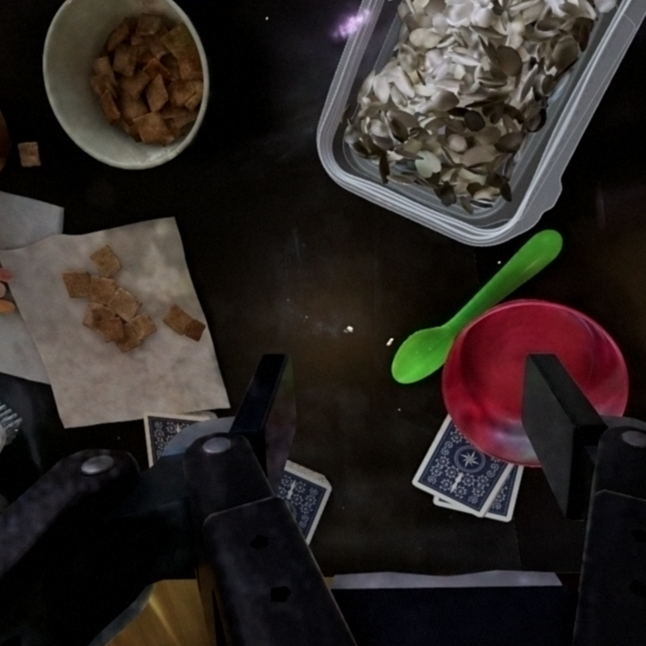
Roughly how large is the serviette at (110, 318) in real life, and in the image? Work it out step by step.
Actual size ≈ 16.4 cm
Edges: (86, 234), (139, 418)
Size in pixels = sqrt((139 - 86)^2 + (418 - 234)^2) = 191 px
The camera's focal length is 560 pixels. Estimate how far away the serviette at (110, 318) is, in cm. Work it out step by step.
Depth = focal length * actual size / size in pixels = 560 * 16.4 / 191 = 48.1 cm
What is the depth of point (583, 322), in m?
0.39
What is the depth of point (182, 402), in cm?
47.6
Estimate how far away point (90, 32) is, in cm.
37.6
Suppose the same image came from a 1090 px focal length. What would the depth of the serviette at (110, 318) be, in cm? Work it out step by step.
Depth = focal length * actual size / size in pixels = 1090 * 16.4 / 191 = 93.6 cm
